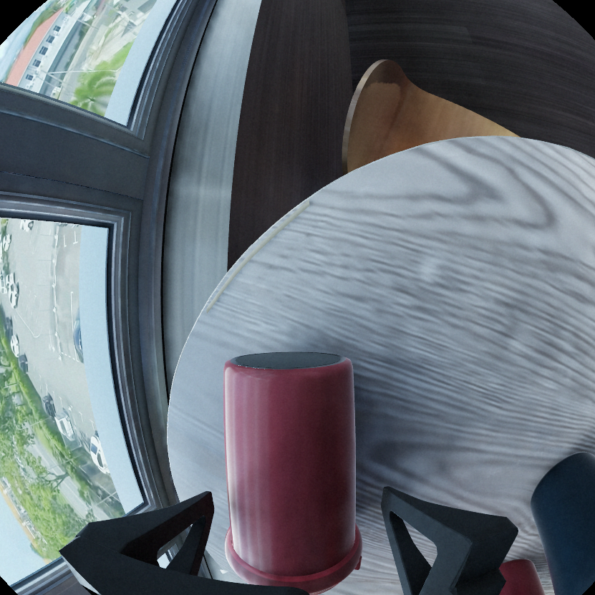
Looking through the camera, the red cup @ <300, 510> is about 0.094m away.
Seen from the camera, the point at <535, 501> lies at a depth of 0.098m.
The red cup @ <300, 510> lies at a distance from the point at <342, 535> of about 0.036m.
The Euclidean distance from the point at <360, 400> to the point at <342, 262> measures 0.082m.
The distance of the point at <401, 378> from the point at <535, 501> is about 0.145m.
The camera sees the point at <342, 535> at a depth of 0.101m.
